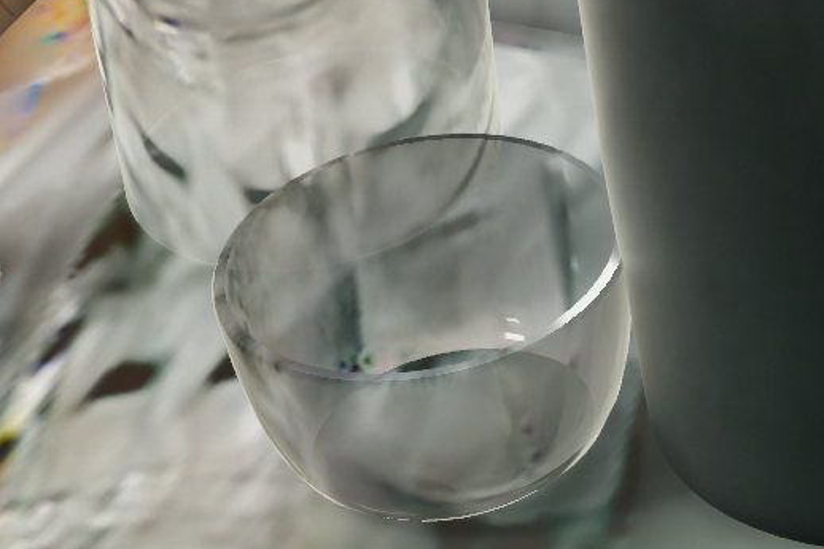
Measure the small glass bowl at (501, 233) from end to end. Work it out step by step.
True size ≈ 6.1 cm
Edge pixels: (235, 370), (626, 287)
Apparent size = √((626 − 235)² + (370 − 287)²) = 400 px
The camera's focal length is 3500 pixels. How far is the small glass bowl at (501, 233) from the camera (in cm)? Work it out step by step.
Depth = focal length × true size / apparent size = 3500 × 6.1 / 400 = 53.4 cm
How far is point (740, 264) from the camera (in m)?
0.506
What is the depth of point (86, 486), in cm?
56.9
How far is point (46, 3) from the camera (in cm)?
69.6
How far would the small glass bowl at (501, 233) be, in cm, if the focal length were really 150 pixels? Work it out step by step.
Depth = focal length × true size / apparent size = 150 × 6.1 / 400 = 2.3 cm
